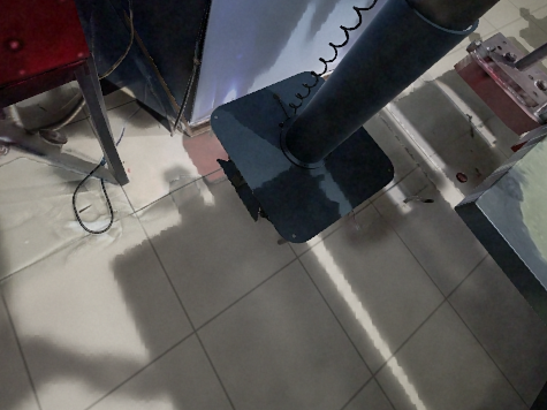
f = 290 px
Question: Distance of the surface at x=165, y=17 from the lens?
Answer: 81.2 cm.

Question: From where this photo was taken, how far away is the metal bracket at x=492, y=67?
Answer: 34.8 cm.

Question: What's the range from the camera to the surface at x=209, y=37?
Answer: 68.6 cm.

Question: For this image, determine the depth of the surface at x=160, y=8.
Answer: 80.7 cm.

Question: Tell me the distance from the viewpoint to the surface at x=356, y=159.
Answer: 108.8 cm.

